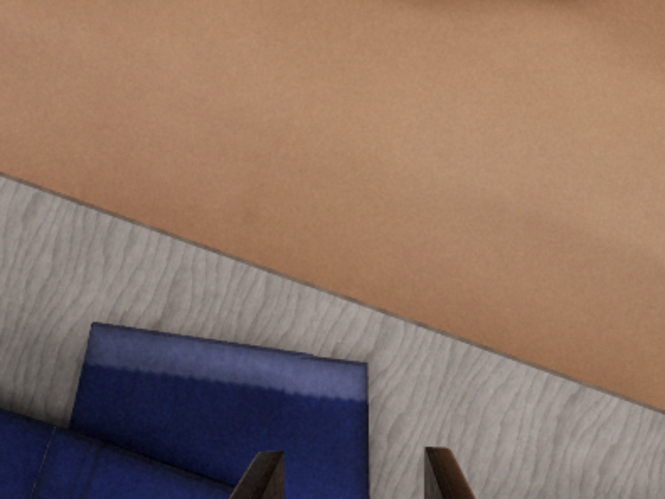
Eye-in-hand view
Operator: How far back from the lens is the surface at (662, 61)?
(A) 0.459 m
(B) 0.275 m
(C) 0.164 m
Robot: (B) 0.275 m
Operator: For the surface at (539, 417) and the surface at (175, 29), whose distance to the camera is larger?
(A) the surface at (539, 417)
(B) the surface at (175, 29)
Robot: (B) the surface at (175, 29)
Operator: Which would the camera see as farther away: the surface at (553, 312) or the surface at (315, 472)?
(A) the surface at (553, 312)
(B) the surface at (315, 472)
Robot: (A) the surface at (553, 312)
Operator: I'd like the distance from the camera to the surface at (288, 311).
(A) 0.104 m
(B) 0.209 m
Robot: (B) 0.209 m
